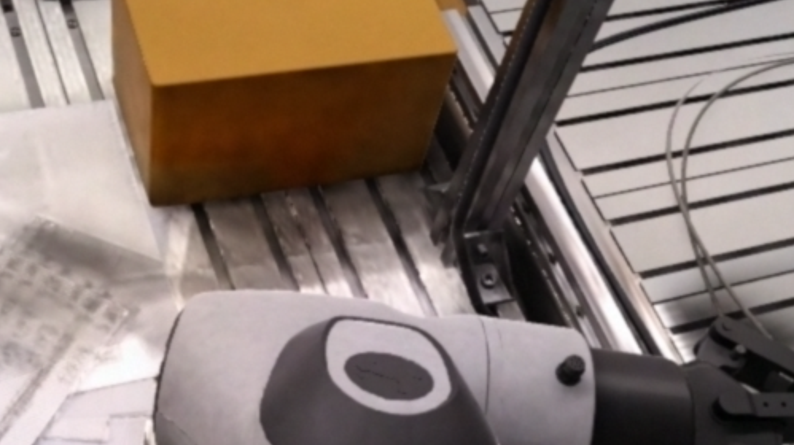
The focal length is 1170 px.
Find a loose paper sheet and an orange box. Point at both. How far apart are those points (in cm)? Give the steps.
Loose paper sheet: at (137, 429), depth ≈ 67.2 cm
Orange box: at (241, 34), depth ≈ 68.7 cm
Difference in the image plane ≈ 23.9 cm
Depth difference = 68.7 − 67.2 = 1.5 cm
Total distance = √(difference in the image plane² + depth difference²) = √(23.9² + 1.5²) = 23.9 cm
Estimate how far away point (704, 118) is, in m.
0.766
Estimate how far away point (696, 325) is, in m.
0.688
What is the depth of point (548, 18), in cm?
58.7
